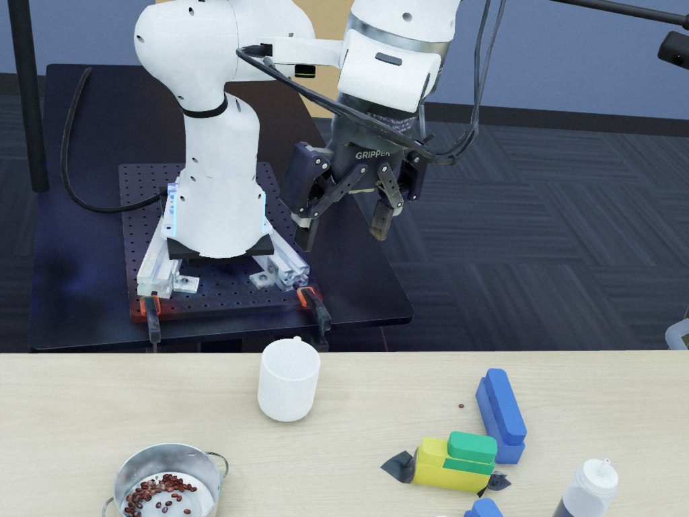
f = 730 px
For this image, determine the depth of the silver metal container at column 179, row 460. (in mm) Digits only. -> 896
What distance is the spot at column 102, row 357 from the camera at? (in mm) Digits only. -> 1047
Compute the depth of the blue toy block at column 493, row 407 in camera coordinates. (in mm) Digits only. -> 1027
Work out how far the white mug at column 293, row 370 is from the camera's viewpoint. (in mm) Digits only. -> 1036
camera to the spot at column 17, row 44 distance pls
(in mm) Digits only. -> 1191
